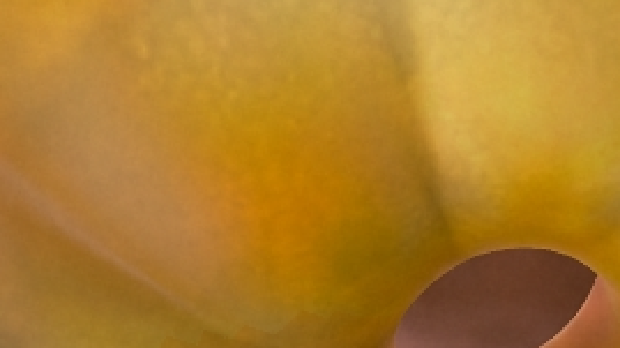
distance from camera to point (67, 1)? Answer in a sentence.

Point (67, 1) sits about 5.6 centimetres away.

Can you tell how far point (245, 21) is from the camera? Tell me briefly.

Depth: 5.4 centimetres.

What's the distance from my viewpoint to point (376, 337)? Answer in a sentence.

I'd say 6.9 centimetres.

